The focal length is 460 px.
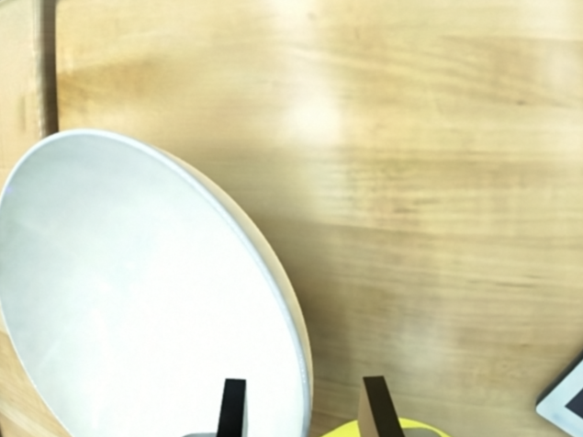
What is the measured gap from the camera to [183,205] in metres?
0.205

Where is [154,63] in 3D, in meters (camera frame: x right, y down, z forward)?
(-0.071, -0.080, 0.223)

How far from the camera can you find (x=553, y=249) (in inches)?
6.55

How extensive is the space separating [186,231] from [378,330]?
0.103 m

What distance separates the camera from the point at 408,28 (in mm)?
169

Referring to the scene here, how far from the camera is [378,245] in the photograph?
0.649 feet

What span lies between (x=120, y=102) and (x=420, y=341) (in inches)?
7.83

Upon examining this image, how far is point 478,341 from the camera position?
189 mm

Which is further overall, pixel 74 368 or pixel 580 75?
pixel 74 368

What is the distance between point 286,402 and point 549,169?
13.9 cm

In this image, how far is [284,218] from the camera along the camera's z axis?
0.214 m

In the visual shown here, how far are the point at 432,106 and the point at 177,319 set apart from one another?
0.170 metres

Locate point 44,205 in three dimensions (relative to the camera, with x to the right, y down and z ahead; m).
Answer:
(-0.119, -0.005, 0.201)

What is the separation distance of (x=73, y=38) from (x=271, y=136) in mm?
147

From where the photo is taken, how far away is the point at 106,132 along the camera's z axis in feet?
0.482

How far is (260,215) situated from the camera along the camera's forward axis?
21.9 cm

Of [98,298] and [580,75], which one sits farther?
[98,298]

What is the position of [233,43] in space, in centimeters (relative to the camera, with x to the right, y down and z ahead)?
(-2.7, -8.1, 20.2)

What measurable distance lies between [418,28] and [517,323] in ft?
0.425

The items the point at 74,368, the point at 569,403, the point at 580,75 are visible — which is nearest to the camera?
the point at 580,75

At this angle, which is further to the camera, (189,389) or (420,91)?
(189,389)

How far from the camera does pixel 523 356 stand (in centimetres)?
18.1

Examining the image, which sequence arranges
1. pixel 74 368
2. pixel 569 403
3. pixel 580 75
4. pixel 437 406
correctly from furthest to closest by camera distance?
1. pixel 74 368
2. pixel 437 406
3. pixel 569 403
4. pixel 580 75
